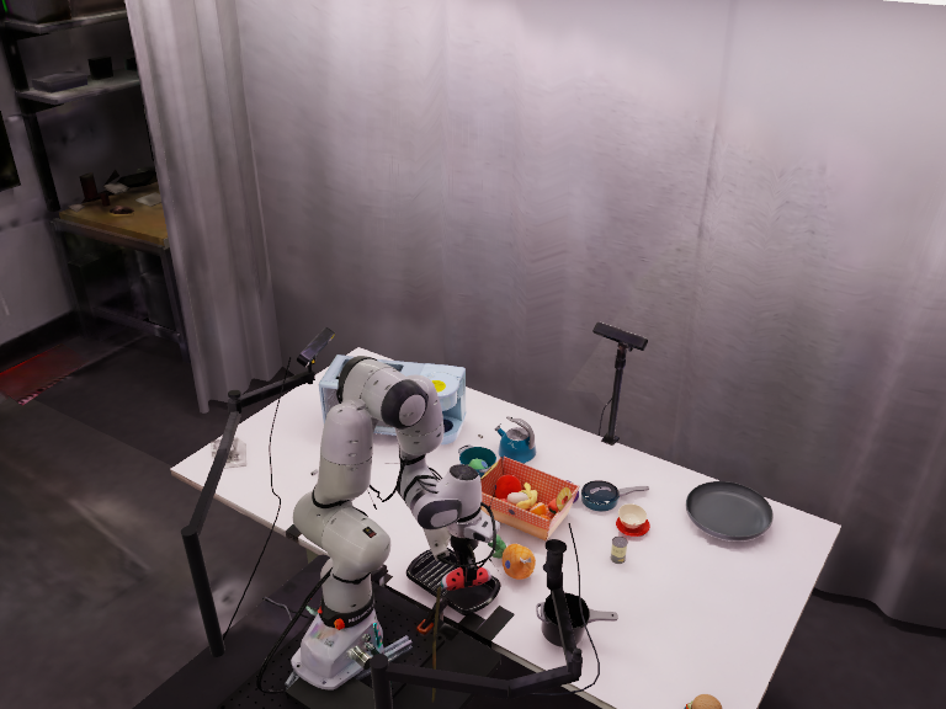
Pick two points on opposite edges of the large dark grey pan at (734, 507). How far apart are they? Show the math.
True span ≈ 24.4 cm
Edge pixels: (686, 511), (772, 511)
Apparent span = 772 - 686 = 86 px
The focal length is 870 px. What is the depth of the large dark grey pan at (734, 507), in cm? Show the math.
Depth = focal length × true span / apparent span = 870 × 24.4 / 86 = 246.8 cm
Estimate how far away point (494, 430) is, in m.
2.91
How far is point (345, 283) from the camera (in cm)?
385.1
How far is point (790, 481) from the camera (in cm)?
311.5
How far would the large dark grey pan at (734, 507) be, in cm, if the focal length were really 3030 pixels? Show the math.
Depth = focal length × true span / apparent span = 3030 × 24.4 / 86 = 859.7 cm
